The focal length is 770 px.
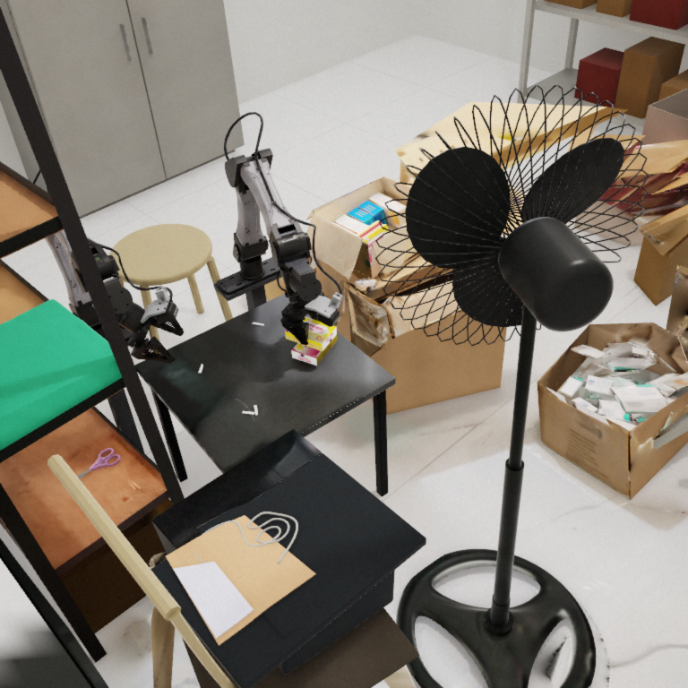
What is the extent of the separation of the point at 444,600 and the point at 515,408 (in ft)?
2.479

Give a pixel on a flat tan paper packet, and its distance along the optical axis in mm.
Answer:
(249, 569), 1322 mm

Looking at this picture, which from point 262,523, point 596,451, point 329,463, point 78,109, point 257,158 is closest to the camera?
point 262,523

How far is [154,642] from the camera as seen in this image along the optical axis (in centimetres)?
154.2

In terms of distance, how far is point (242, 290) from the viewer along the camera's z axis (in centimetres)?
212.1

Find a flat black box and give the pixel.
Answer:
[315,528]

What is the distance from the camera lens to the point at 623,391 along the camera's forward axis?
6.800 feet

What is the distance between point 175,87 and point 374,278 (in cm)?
173.5

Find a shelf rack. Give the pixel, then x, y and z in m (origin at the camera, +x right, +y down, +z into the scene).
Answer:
(36,511), at (-0.688, 0.376, 1.722)

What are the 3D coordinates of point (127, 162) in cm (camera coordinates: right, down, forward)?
(-93.1, -78.0, 331.2)

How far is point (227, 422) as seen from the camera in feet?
5.761

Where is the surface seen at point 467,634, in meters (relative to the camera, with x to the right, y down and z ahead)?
(0.279, 0.659, 1.747)

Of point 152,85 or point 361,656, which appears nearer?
point 361,656

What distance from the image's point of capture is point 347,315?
7.541 ft

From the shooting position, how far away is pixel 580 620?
1.771 m

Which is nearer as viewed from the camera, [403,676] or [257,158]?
[403,676]

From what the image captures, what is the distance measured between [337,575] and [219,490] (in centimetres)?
29.9

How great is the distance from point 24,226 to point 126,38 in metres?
2.067

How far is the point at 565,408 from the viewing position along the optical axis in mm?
2059

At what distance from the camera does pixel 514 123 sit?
9.174ft

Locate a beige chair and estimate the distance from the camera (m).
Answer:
[139,570], 1.032 m
